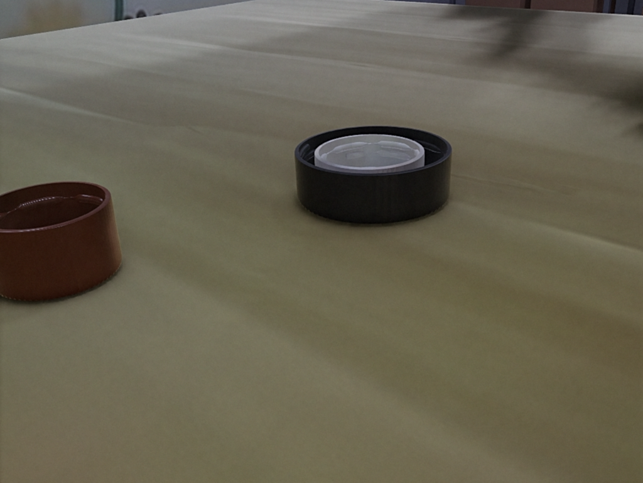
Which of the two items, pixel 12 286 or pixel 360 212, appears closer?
pixel 12 286

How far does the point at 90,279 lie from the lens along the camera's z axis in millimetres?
150

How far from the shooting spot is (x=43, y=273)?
14.4 centimetres

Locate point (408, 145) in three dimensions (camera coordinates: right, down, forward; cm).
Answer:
(2.5, -2.7, 19.6)

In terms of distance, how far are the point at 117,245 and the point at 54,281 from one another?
17 mm

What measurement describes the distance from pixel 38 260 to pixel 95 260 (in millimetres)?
12

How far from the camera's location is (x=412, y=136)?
20.3 cm

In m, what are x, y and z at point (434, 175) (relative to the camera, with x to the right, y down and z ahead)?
(0.029, -0.017, 0.175)

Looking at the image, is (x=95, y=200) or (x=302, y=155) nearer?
(x=95, y=200)

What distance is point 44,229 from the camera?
140mm

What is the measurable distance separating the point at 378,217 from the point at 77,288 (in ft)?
0.244

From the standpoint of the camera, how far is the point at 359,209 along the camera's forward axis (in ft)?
0.569

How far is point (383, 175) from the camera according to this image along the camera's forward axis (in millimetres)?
169

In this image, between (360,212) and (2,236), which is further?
(360,212)

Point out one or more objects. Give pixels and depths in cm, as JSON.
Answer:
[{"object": "black lid", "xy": [425, 199], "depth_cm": 17.6}, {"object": "dark red bottle cap", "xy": [54, 252], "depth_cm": 14.3}]

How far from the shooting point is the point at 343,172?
0.563 ft

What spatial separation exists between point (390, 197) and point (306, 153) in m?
0.037

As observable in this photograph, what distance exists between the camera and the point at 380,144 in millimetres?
201
